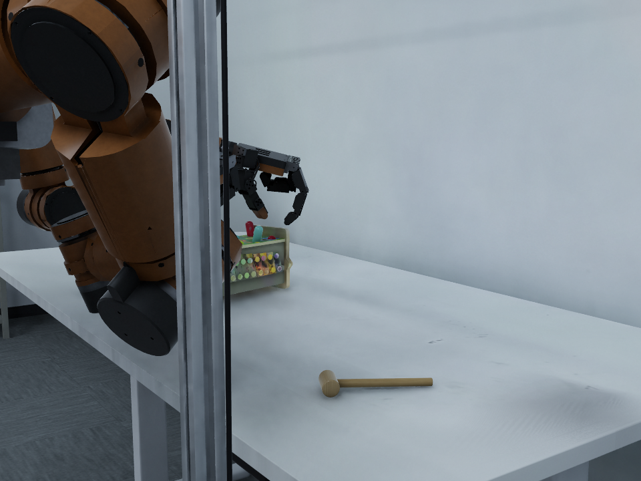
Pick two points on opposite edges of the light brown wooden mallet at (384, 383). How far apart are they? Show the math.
Real span ~ 16.1 cm
Opposite edges: (319, 383), (432, 383)
Span in pixels = 432 - 319 = 113 px
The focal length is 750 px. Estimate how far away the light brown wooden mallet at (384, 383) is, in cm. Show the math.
Distance from the camera = focal length * real span / span in pixels = 750 * 16.1 / 113 = 106.9 cm
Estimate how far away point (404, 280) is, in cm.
178.1
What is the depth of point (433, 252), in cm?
189.0
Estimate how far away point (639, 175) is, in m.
1.41
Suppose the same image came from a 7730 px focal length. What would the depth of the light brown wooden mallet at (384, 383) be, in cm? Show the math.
Distance from the camera = focal length * real span / span in pixels = 7730 * 16.1 / 113 = 1101.4 cm
